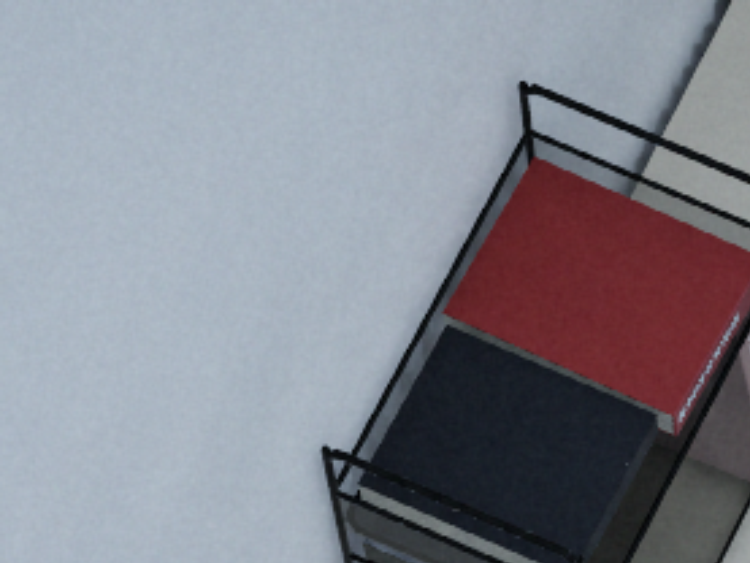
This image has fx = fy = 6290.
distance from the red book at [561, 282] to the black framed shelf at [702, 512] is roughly 0.34 m
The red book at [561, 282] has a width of 0.19 m.
